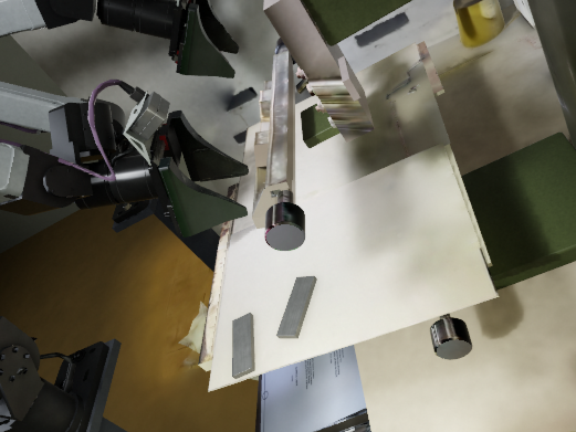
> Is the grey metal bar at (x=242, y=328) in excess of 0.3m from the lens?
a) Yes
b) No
a
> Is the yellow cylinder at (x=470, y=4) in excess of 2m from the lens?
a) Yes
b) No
b
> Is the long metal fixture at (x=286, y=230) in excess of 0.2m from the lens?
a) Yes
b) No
a
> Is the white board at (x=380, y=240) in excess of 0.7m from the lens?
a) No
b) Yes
a
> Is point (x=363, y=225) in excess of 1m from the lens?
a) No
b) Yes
a
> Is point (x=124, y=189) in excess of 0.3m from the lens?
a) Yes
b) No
a
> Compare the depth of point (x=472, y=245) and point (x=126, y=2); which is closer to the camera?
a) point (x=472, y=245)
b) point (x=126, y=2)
a
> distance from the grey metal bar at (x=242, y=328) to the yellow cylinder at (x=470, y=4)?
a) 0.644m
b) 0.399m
a
